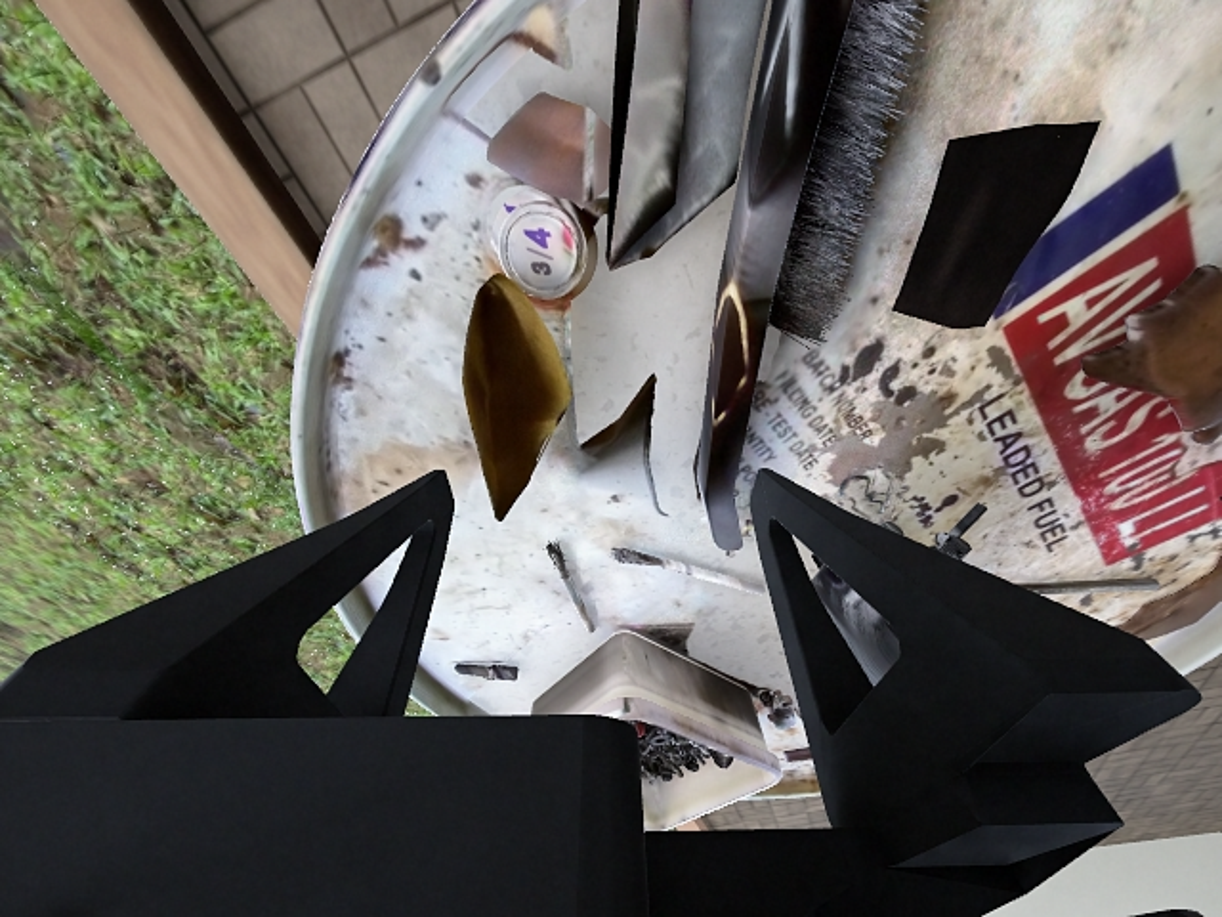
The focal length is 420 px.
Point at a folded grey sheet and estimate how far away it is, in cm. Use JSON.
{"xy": [682, 165], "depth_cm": 13.9}
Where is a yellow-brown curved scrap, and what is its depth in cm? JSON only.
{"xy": [505, 405], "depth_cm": 17.1}
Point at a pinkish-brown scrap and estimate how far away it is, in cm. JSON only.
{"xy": [568, 157], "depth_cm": 13.7}
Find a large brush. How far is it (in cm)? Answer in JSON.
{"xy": [804, 201], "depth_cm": 13.3}
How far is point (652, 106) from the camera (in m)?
0.118
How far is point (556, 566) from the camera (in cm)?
24.0
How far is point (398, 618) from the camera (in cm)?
9.9
